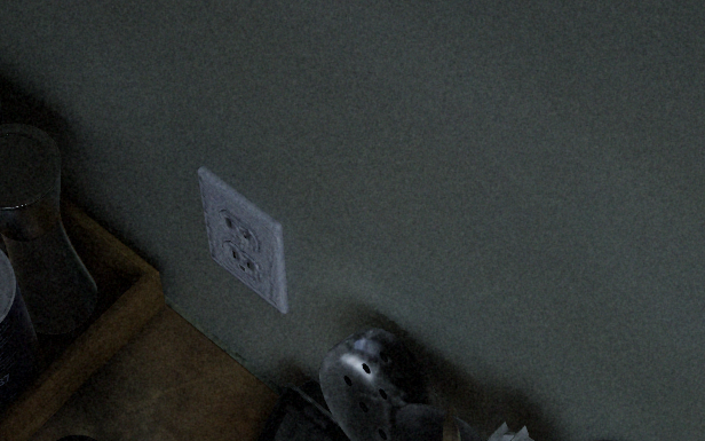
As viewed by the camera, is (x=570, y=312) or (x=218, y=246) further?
(x=218, y=246)

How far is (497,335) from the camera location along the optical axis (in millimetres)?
965

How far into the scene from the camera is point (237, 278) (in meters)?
1.18

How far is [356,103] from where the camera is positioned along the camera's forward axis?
88.7 cm

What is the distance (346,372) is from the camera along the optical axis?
3.453 ft

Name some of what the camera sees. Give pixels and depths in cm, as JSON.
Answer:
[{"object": "utensil", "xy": [452, 438], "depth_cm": 96.3}]

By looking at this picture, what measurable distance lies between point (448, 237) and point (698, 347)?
0.525 ft

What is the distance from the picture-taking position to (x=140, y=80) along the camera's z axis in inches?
42.17

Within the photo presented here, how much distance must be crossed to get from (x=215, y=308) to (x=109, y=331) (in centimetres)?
7.9

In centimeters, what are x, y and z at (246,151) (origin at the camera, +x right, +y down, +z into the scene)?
(-6.1, -4.0, 103.2)

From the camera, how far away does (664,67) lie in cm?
67.9

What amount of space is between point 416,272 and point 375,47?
0.616 ft

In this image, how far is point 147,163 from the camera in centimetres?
116.6

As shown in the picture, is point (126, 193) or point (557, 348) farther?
point (126, 193)

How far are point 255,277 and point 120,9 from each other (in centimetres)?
21.9

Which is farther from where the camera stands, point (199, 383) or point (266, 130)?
point (199, 383)

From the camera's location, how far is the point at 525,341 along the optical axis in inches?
37.21

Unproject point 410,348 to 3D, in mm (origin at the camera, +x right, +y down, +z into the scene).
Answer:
(35, 77, 1069)
